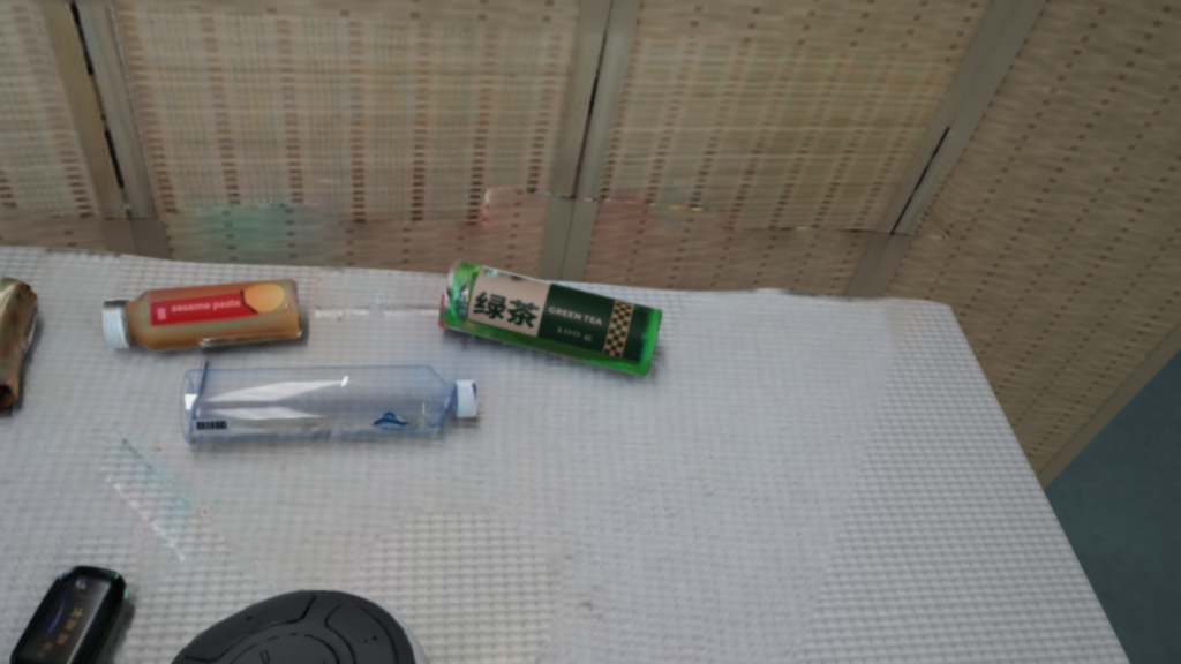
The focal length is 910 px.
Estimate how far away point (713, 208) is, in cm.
114.1
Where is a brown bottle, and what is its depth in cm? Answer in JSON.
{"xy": [165, 331], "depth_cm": 75.8}
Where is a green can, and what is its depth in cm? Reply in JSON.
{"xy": [592, 342], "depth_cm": 81.7}
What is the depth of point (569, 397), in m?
0.83
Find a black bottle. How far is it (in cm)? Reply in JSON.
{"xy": [64, 628], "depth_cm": 59.1}
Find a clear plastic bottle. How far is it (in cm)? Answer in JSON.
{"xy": [207, 394], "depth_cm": 70.2}
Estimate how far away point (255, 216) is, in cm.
98.7
